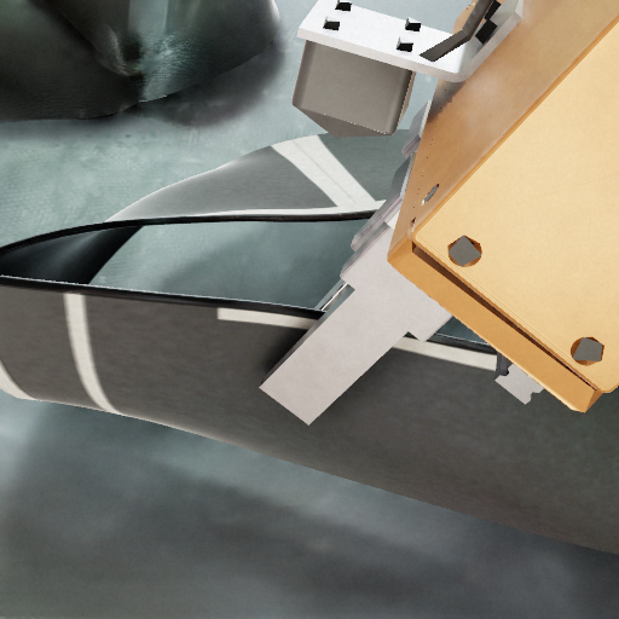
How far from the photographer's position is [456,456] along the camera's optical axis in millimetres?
295

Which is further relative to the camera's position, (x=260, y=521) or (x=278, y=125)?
(x=278, y=125)

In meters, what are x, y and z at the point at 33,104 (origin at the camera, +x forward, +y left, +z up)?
(0.438, 0.104, 0.077)

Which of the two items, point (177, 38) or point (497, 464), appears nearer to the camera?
point (497, 464)

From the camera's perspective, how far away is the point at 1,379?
12.67 inches

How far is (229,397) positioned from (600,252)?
0.143 metres

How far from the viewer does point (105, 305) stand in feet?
0.950

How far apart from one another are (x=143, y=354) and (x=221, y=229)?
0.383ft

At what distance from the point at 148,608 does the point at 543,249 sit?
175mm

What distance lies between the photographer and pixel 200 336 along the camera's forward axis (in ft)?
0.968

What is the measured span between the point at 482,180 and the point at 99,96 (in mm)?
286

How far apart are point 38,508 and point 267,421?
0.075 m

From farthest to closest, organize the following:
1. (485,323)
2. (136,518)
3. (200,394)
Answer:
(136,518), (200,394), (485,323)

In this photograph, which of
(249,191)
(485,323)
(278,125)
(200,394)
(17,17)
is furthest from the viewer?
(278,125)

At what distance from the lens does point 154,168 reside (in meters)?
0.430

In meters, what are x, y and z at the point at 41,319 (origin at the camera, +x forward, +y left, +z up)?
(0.296, 0.068, -0.003)

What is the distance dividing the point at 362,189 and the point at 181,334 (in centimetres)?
9.9

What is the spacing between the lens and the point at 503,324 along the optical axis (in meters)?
0.191

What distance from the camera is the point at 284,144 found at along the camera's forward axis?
40.2 centimetres

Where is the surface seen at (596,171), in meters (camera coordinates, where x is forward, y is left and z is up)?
(0.176, -0.044, 0.021)

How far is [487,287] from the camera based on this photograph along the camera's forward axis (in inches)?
7.42

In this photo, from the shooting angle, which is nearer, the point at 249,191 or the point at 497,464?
the point at 497,464

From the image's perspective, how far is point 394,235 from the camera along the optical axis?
196mm
